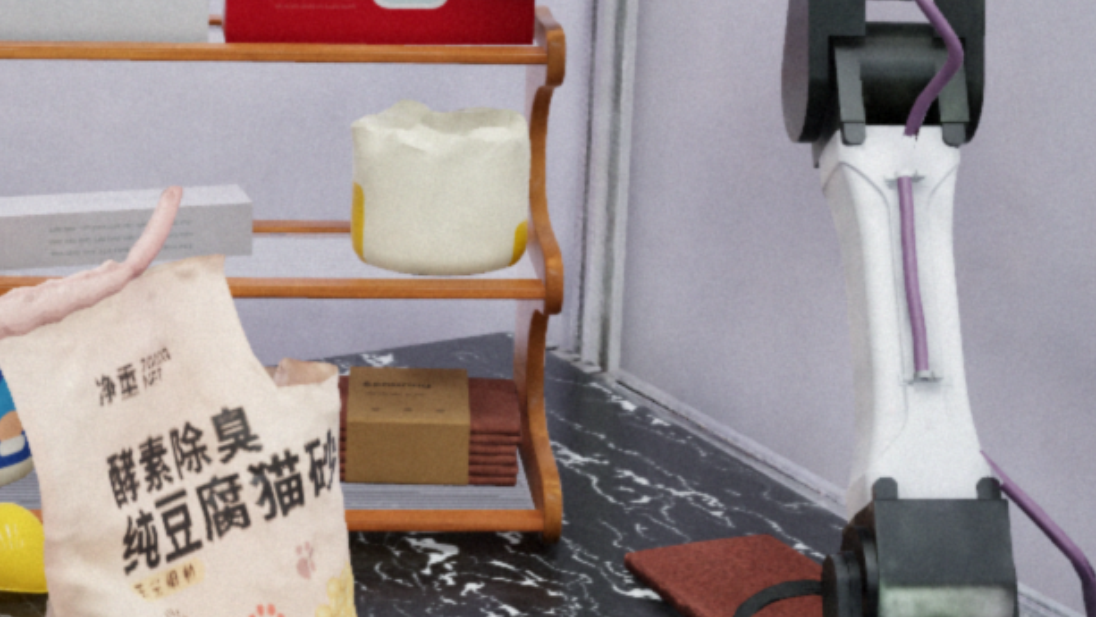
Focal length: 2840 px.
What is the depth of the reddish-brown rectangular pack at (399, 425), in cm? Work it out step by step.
Real span ≈ 7.7 cm
Opposite edges: (347, 424), (469, 427)
Span in the image = √((469 - 347)² + (427 - 424)²) = 122 px
Depth = focal length · real span / span in the image = 2840 · 7.7 / 122 = 179.2 cm
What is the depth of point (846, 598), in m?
1.354
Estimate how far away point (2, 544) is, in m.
1.637
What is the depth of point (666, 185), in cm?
213.5
